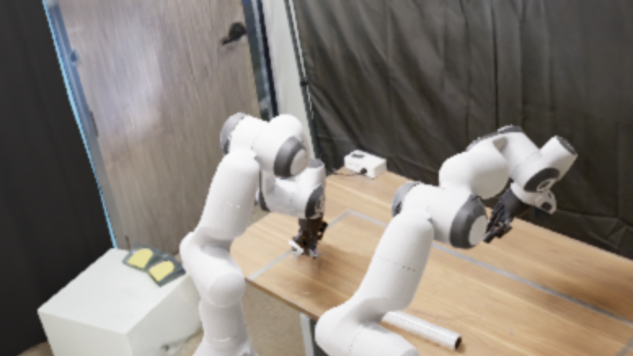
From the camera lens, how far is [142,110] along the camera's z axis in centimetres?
393.7

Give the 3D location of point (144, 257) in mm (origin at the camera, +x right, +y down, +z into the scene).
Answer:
(-755, 348, 3749)

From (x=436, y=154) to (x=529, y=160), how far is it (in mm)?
794

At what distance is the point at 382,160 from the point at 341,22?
1.680 ft

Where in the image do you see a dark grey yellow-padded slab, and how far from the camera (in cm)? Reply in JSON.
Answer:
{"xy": [146, 260], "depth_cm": 372.6}

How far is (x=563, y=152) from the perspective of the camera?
6.953 feet

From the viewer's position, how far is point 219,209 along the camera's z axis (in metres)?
2.01

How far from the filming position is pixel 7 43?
3.31 metres

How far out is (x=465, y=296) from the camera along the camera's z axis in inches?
96.43

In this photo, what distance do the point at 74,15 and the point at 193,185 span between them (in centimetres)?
108.1

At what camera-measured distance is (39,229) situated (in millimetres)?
3648

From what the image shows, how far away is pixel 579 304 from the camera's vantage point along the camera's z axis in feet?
7.76

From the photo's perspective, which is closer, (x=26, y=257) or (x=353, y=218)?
(x=353, y=218)

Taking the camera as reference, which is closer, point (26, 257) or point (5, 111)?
point (5, 111)

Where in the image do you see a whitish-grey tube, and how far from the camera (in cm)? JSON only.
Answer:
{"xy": [411, 322], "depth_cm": 231.5}

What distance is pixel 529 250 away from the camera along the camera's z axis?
260.3 cm

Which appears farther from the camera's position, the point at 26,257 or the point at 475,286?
the point at 26,257

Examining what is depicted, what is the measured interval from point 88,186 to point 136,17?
76.3cm

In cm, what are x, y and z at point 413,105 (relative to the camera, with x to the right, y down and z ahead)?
(31.8, -23.5, 283.7)
